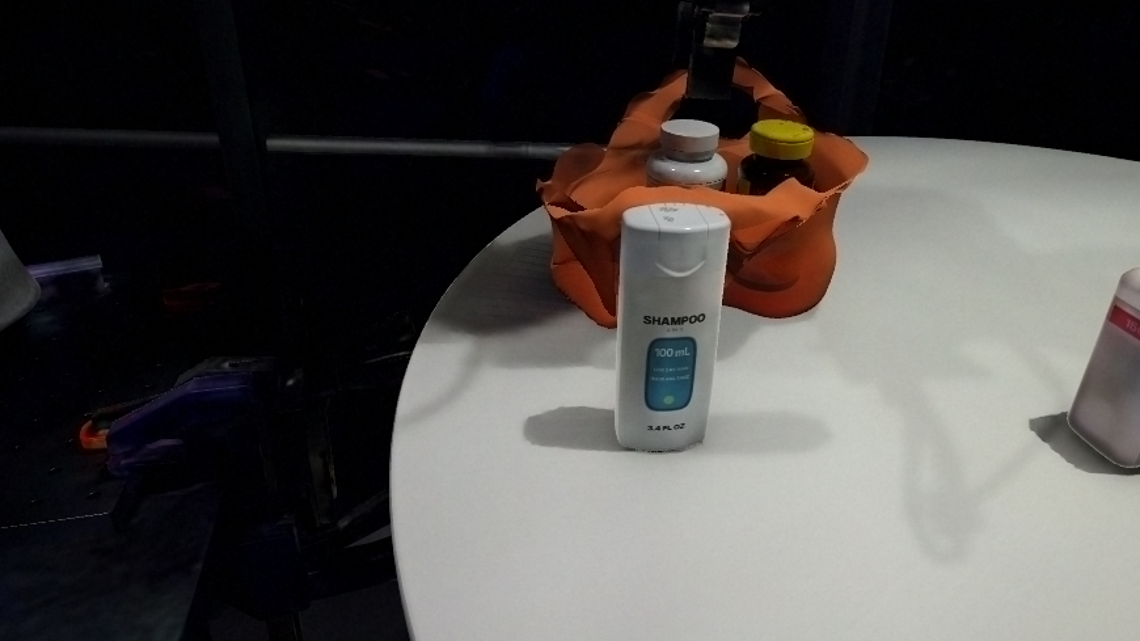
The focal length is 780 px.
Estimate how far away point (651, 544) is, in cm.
32.4
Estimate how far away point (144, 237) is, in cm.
73.0
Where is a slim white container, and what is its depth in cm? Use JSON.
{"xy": [661, 389], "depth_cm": 35.8}
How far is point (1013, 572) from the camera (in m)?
0.319
